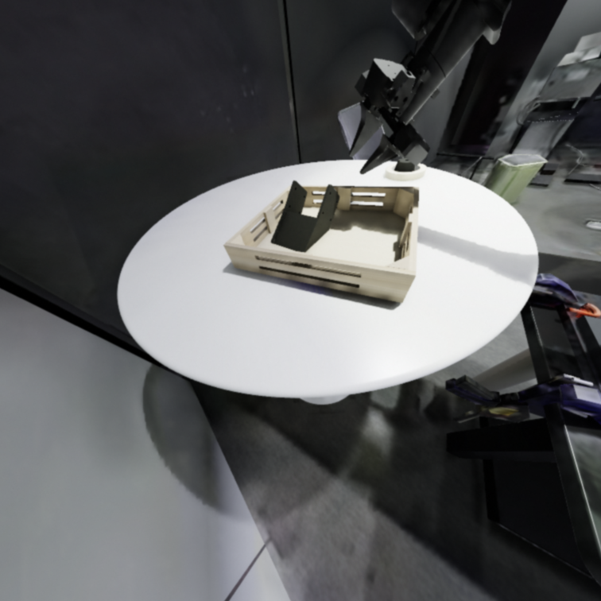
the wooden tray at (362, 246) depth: 0.341 metres
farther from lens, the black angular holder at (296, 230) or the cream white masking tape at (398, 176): The cream white masking tape
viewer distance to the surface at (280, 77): 0.899 metres
